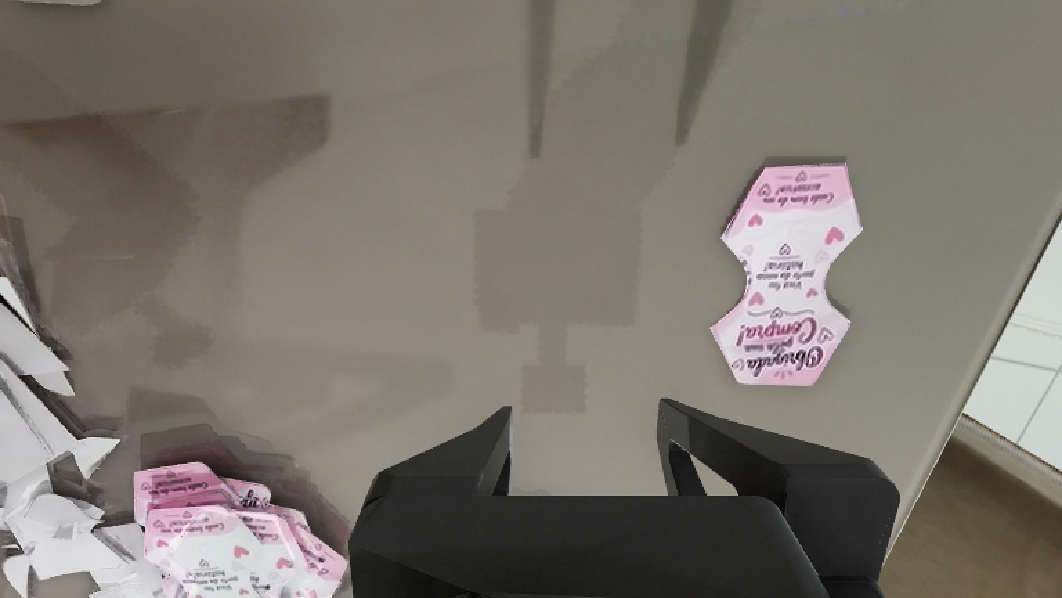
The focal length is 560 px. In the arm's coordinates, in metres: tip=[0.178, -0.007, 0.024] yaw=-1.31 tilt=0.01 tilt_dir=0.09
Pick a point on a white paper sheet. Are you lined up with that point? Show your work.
White paper sheet: at (24, 396)
Where the gripper would land: (573, 358)
Gap right in the picture ≈ -0.213 m
Gap up in the picture ≈ -0.016 m
Picture right, in the arm's axes = (cos(yaw), sin(yaw)) = (cos(-1.31), sin(-1.31)) = (0.258, -0.966)
Picture up, in the arm's axes = (-sin(yaw), cos(yaw)) = (0.966, 0.258)
Move = gap right * picture right + gap up * picture up = -0.213 * (0.258, -0.966) + (-0.016) * (0.966, 0.258) = (-0.070, 0.202) m
Goal = tip + move = (0.178, -0.007) + (-0.070, 0.202) = (0.108, 0.195) m
Distance to move = sqrt((-0.070)^2 + 0.202^2) = 0.214 m
Lined up (within 0.02 m)? 0.214 >= 0.02, so no
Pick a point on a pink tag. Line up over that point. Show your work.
Pink tag: at (170, 541)
Where the gripper would land: (573, 358)
Gap right in the picture ≈ -0.164 m
Gap up in the picture ≈ -0.077 m
Picture right, in the arm's axes = (cos(yaw), sin(yaw)) = (cos(-1.31), sin(-1.31)) = (0.258, -0.966)
Picture up, in the arm's axes = (-sin(yaw), cos(yaw)) = (0.966, 0.258)
Move = gap right * picture right + gap up * picture up = -0.164 * (0.258, -0.966) + (-0.077) * (0.966, 0.258) = (-0.117, 0.139) m
Goal = tip + move = (0.178, -0.007) + (-0.117, 0.139) = (0.061, 0.132) m
Distance to move = sqrt((-0.117)^2 + 0.139^2) = 0.182 m
Lined up to begin with (within 0.02 m)? 0.182 >= 0.02, so no
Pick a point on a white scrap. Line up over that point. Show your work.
White scrap: at (18, 357)
Where the gripper would land: (573, 358)
Gap right in the picture ≈ -0.212 m
Gap up in the picture ≈ 0.001 m
Picture right, in the arm's axes = (cos(yaw), sin(yaw)) = (cos(-1.31), sin(-1.31)) = (0.258, -0.966)
Picture up, in the arm's axes = (-sin(yaw), cos(yaw)) = (0.966, 0.258)
Move = gap right * picture right + gap up * picture up = -0.212 * (0.258, -0.966) + 0.001 * (0.966, 0.258) = (-0.054, 0.205) m
Goal = tip + move = (0.178, -0.007) + (-0.054, 0.205) = (0.124, 0.198) m
Distance to move = sqrt((-0.054)^2 + 0.205^2) = 0.212 m
Lined up to begin with (within 0.02 m)? 0.212 >= 0.02, so no
